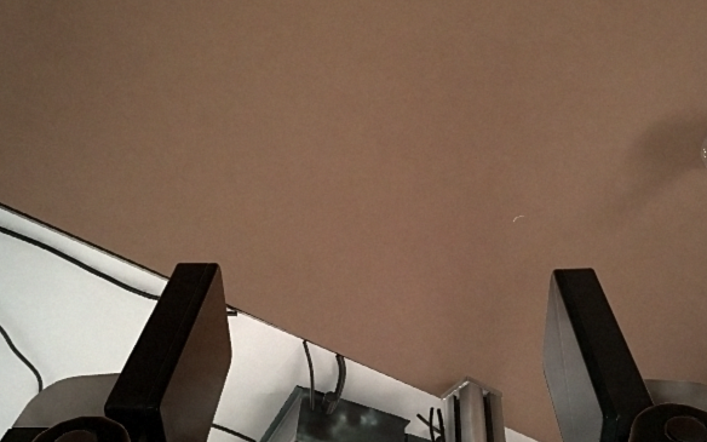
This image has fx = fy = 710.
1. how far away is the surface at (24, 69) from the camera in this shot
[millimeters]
486 millimetres
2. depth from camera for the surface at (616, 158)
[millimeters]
495 millimetres
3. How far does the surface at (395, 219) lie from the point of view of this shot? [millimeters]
546 millimetres
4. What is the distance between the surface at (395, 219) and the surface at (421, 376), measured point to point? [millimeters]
194 millimetres
